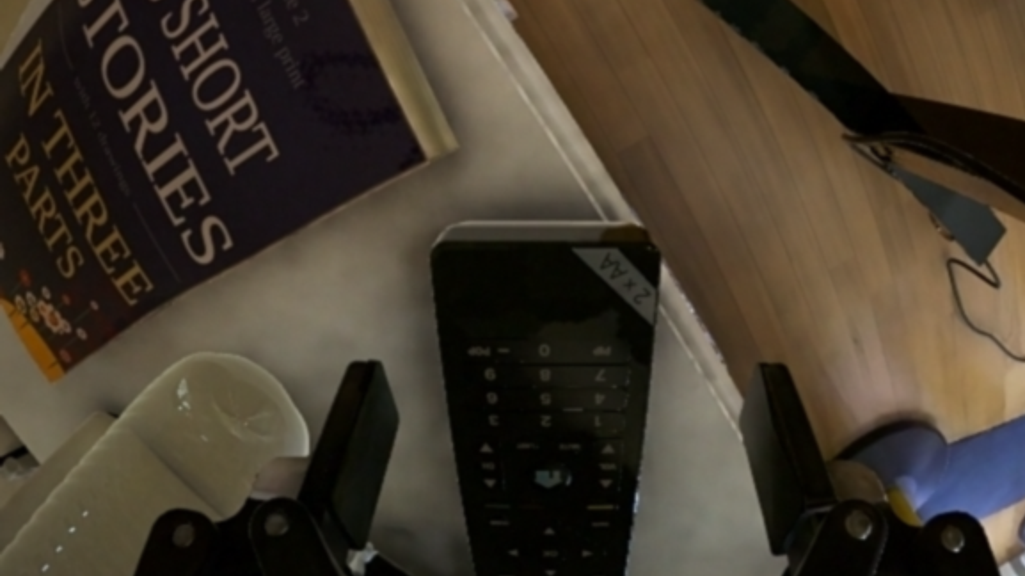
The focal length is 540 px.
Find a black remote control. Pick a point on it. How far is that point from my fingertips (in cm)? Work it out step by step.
Where the fingertips would meet: pixel (568, 359), depth ≈ 12.7 cm
Black remote control: pixel (523, 303), depth ≈ 12.8 cm
Ahead = object depth − fingertip depth = 12.8 − 12.7 = 0.1 cm
Right of the fingertips ≈ -1.1 cm
Down from the fingertips ≈ -1.3 cm
Straight-line distance = √(ahead² + right² + down²) = √(0.1² + (-1.1)² + (-1.3)²) = 1.7 cm
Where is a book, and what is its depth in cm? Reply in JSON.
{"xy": [130, 146], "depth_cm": 10.9}
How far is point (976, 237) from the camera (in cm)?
66.9
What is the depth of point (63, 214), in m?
0.115
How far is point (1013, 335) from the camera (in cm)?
89.3
